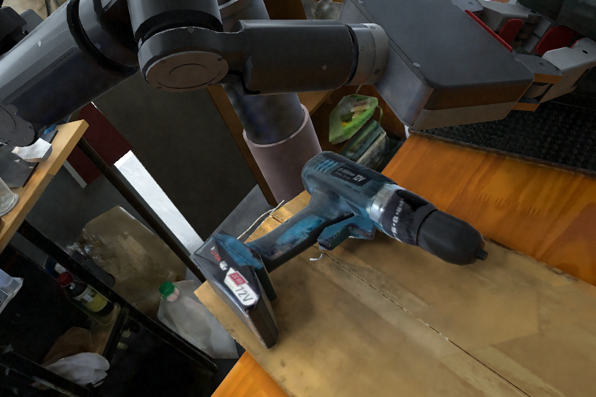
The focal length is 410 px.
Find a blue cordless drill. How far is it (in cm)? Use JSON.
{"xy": [242, 275], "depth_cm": 38.7}
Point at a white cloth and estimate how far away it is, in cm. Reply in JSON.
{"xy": [85, 371], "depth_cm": 99.0}
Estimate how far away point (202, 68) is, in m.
0.276
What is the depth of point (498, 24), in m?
0.411
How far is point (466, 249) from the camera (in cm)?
35.7
